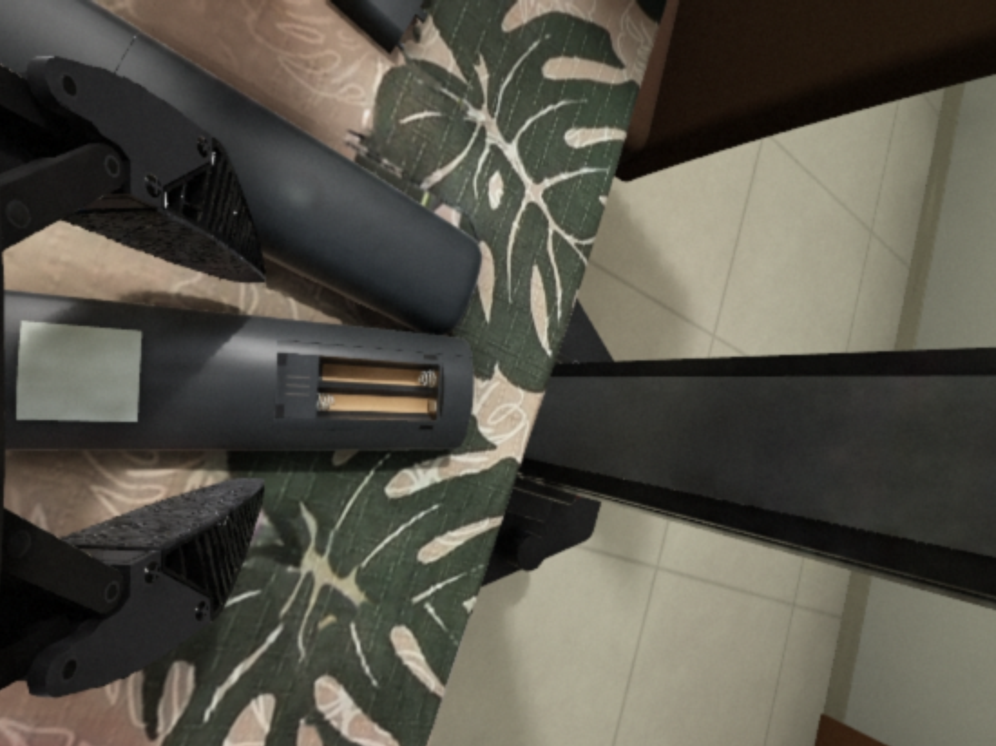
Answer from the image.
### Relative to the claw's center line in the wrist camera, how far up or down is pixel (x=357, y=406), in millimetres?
down: 10 millimeters

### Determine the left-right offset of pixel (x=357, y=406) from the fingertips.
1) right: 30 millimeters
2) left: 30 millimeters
1)

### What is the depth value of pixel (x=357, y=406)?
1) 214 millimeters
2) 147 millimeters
1)

